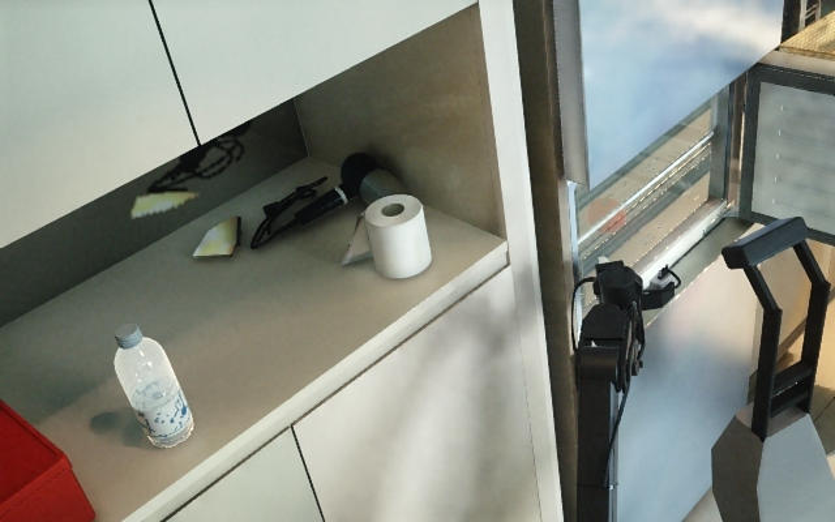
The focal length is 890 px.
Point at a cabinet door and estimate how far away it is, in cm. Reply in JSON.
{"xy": [457, 428], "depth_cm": 152.6}
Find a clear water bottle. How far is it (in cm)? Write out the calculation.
Pixel: (162, 401)
Opposite edges: (131, 404), (178, 382)
Size in pixels = √((178 − 131)² + (404 − 382)²) = 52 px
Physical size ≈ 6.4 cm
Depth = focal length × physical size ÷ size in pixels = 890 × 6.4 ÷ 52 = 109.5 cm
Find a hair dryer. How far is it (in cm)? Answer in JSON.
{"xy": [359, 183], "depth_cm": 155.0}
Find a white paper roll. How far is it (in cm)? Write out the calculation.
Pixel: (399, 225)
Opposite edges: (382, 275), (401, 194)
Size in pixels = √((401 − 382)² + (275 − 194)²) = 83 px
Physical size ≈ 13.1 cm
Depth = focal length × physical size ÷ size in pixels = 890 × 13.1 ÷ 83 = 140.5 cm
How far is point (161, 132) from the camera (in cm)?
95.0
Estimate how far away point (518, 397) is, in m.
1.63
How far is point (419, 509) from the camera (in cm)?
153.2
